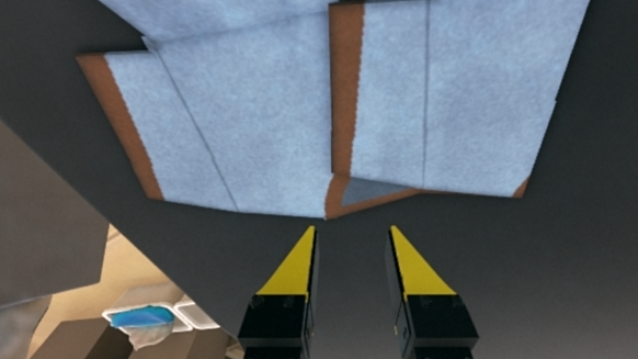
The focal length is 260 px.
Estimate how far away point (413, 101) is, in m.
0.157
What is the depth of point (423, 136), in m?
0.172
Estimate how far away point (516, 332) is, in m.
0.352
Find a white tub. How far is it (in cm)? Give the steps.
Pixel: (156, 312)
Opposite edges: (138, 286), (155, 343)
Span in the image = √((155 - 138)² + (343 - 286)²) = 59 px
Real span ≈ 35.1 cm
Depth = focal length · real span / span in the image = 260 · 35.1 / 59 = 154.7 cm
